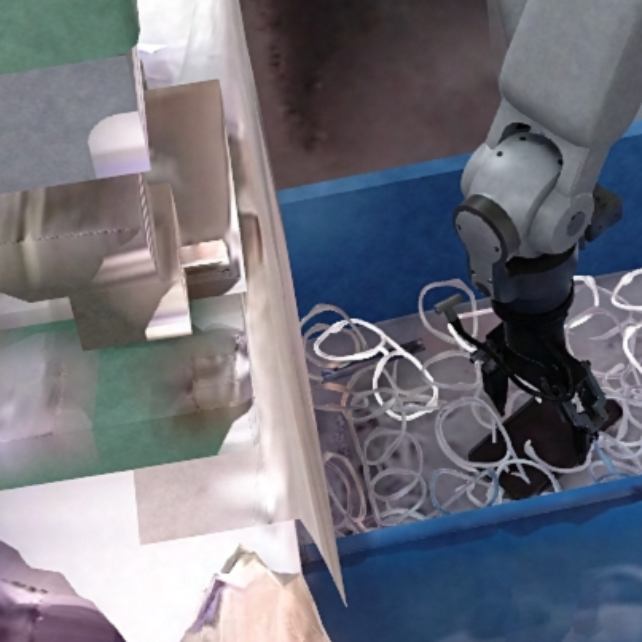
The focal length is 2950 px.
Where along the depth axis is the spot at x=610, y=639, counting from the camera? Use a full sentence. In this image, the depth of the spot at x=610, y=639 is roughly 2.49 metres.
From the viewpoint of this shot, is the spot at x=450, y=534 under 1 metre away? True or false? False
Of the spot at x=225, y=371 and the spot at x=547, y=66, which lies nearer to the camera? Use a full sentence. Between the spot at x=547, y=66 and the spot at x=225, y=371, the nearer to the camera turns out to be the spot at x=225, y=371.
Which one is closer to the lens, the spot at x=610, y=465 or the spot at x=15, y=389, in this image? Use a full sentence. Of the spot at x=610, y=465 and the spot at x=15, y=389, the shallower in depth is the spot at x=15, y=389.
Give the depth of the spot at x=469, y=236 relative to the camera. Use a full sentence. The camera sees the spot at x=469, y=236 at a depth of 2.28 metres.
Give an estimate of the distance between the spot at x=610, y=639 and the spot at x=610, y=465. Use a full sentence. The real-world distance between the spot at x=610, y=639 and the spot at x=610, y=465 is approximately 0.16 metres.
